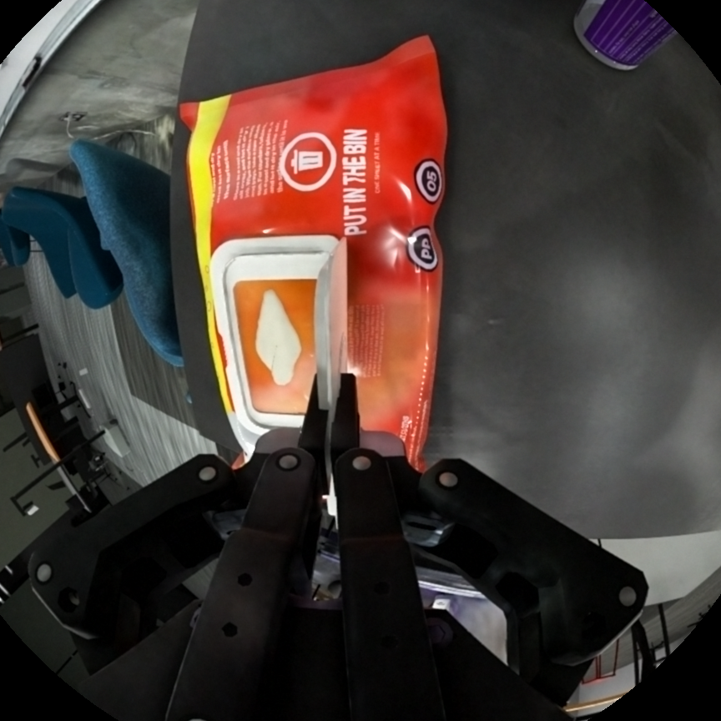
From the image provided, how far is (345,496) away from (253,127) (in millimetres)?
151

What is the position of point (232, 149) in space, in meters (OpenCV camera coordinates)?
(-0.061, -0.099, 0.113)

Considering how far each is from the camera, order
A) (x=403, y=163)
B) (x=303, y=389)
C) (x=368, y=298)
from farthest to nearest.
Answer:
1. (x=303, y=389)
2. (x=368, y=298)
3. (x=403, y=163)

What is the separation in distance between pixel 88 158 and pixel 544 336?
2.185ft

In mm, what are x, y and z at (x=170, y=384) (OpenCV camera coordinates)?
(-1205, 169, 1705)

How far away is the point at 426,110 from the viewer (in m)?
0.099

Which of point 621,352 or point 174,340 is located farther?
point 174,340

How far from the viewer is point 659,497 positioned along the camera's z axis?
17.2cm

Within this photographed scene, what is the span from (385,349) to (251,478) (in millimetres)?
94

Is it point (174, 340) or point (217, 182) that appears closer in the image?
point (217, 182)

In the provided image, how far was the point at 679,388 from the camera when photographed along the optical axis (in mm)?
136

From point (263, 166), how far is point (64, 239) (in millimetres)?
1702

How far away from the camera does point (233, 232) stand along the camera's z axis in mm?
122

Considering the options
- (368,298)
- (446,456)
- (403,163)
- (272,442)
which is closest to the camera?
(272,442)

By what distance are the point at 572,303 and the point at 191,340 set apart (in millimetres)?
291

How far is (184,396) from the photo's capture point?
1704 mm

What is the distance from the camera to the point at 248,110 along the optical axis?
110mm

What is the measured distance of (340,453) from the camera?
2.91 inches

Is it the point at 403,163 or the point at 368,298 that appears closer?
the point at 403,163

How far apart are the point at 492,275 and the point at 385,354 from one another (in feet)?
0.248

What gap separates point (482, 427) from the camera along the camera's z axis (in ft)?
0.645

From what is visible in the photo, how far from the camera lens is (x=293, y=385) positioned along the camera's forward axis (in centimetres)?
15.7

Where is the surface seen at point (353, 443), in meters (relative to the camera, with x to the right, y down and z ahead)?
(-0.002, 0.021, 0.075)
